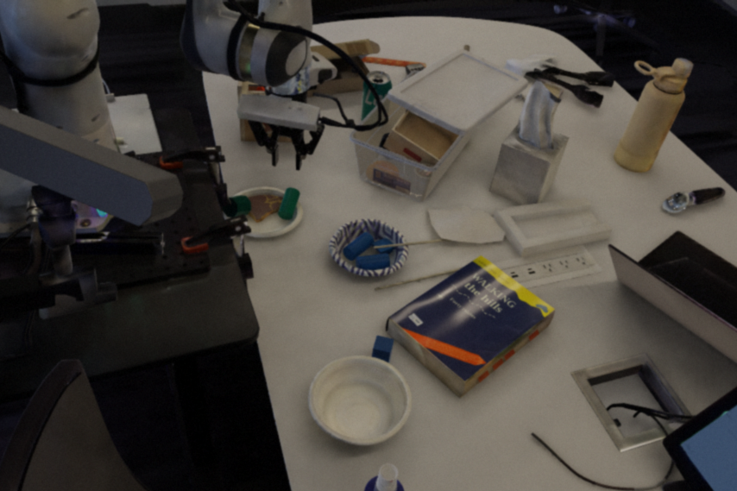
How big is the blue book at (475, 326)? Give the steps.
Real span: about 18.4 cm
Opposite edges: (439, 283), (504, 362)
Span in the image = sqrt((504 - 439)^2 + (362 - 283)^2) = 102 px
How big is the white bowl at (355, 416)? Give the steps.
Real span: about 15.5 cm
Opposite edges: (308, 400), (411, 400)
Span in the image = 411 - 308 = 103 px
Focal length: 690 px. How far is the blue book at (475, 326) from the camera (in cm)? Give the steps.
Distance = focal length * real span / span in the image = 690 * 18.4 / 102 = 124.5 cm
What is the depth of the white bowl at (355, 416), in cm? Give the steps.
Distance = focal length * real span / span in the image = 690 * 15.5 / 103 = 103.8 cm
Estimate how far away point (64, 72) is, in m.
0.86
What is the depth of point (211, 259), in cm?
108.9
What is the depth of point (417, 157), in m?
1.48
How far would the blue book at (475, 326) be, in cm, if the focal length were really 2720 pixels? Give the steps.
Distance = focal length * real span / span in the image = 2720 * 18.4 / 102 = 490.7 cm
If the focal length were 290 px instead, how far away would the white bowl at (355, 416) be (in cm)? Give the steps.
Distance = focal length * real span / span in the image = 290 * 15.5 / 103 = 43.6 cm
